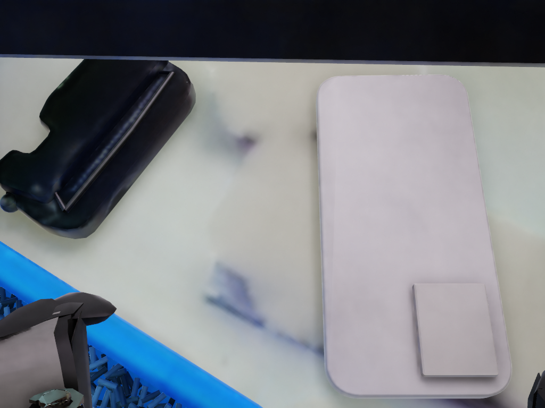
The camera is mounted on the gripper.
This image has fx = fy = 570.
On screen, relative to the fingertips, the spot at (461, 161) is higher.
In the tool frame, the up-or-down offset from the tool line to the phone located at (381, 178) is 0.031 metres up.
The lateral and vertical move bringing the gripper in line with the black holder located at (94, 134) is 0.100 metres left and 0.053 metres up.
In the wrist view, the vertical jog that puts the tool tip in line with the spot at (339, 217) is 0.014 metres up.
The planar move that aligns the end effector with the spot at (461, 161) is 0.085 metres right and 0.039 metres up.
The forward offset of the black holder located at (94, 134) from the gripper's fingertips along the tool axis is 0.144 metres.
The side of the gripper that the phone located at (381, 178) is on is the right.
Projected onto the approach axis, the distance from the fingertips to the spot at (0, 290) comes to 0.113 metres.
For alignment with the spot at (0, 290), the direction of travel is left.
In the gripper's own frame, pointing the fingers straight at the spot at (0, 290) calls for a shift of 0.139 metres left and 0.019 metres down.
